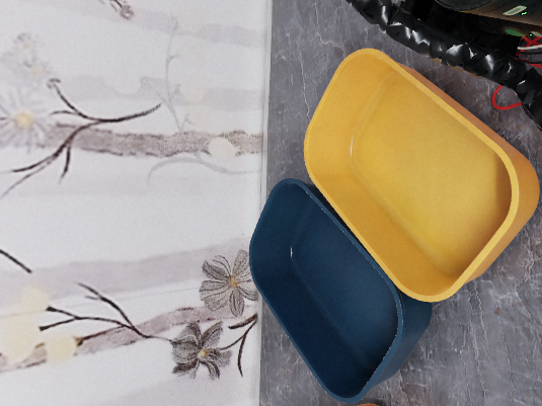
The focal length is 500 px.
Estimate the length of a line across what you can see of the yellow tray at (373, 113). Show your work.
Physical size ≈ 16.3 cm
Edge pixels: (356, 237), (462, 107)
Apparent size = √((462 − 356)² + (237 − 107)²) = 168 px
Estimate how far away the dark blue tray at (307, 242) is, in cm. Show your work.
Physical size ≈ 24.5 cm
Edge pixels: (256, 223), (399, 368)
Apparent size = √((399 − 256)² + (368 − 223)²) = 204 px
Distance = focal length × physical size ÷ apparent size = 500 × 24.5 ÷ 204 = 60.0 cm
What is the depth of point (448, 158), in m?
0.50
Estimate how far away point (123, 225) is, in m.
0.67
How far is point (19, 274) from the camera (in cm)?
59.5
